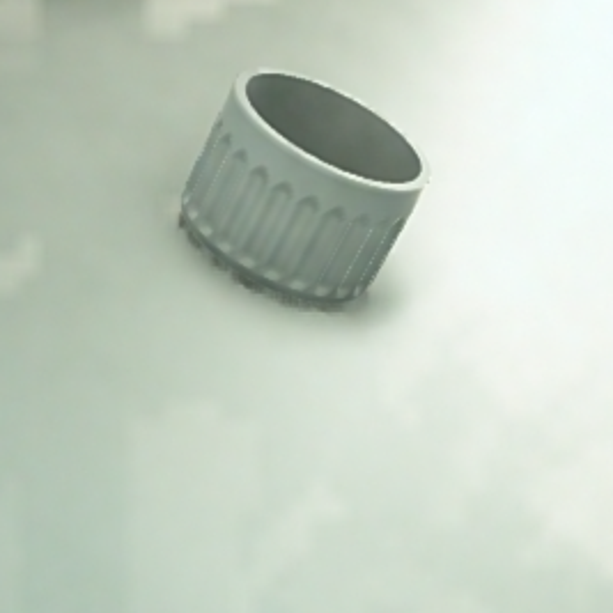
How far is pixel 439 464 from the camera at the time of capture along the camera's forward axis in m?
0.301

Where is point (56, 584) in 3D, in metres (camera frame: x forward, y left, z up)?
(0.242, 0.026, -0.028)

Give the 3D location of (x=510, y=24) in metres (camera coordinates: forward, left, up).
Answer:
(0.471, -0.040, 0.056)

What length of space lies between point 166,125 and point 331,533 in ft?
0.318

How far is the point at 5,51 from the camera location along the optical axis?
34.9cm

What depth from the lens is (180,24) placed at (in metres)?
0.389

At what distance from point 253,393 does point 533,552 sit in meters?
0.040

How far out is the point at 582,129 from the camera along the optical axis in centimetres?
43.7

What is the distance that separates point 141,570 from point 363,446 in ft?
0.173

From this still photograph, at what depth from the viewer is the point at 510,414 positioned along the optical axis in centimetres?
32.3

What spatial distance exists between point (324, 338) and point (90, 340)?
0.041 metres

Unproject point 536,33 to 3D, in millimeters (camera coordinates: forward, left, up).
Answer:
(474, -46, 54)

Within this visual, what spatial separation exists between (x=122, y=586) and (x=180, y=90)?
0.440 ft

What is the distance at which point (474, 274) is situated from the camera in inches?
14.09

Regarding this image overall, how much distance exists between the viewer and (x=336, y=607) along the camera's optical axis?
0.860 feet

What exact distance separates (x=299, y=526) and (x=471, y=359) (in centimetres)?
6.6

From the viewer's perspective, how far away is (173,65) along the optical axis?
1.225ft

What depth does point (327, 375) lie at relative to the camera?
0.308m
